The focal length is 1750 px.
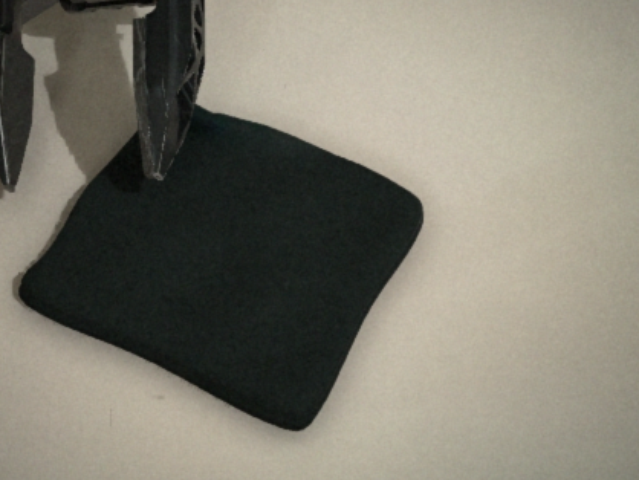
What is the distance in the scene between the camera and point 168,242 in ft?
1.886

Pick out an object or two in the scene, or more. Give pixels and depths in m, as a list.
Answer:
- black cloth [228, 298]: 0.562 m

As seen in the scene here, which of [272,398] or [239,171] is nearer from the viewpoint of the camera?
[272,398]

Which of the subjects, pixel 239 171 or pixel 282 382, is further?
pixel 239 171

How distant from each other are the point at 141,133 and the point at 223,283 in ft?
0.184

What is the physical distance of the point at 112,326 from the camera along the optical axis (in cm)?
55.3

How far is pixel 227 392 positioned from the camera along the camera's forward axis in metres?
0.544

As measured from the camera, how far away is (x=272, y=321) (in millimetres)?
559

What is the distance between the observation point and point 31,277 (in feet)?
1.839

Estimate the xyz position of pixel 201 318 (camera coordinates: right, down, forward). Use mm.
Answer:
(-38, 25, 556)

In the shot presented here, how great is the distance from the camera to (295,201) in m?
0.594

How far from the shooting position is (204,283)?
569mm

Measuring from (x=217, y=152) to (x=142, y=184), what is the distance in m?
0.031

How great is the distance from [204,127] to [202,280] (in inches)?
2.93

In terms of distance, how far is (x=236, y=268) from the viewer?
1.883 feet

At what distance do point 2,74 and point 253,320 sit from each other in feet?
0.395

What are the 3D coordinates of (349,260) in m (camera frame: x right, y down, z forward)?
(0.010, 0.007, 0.581)
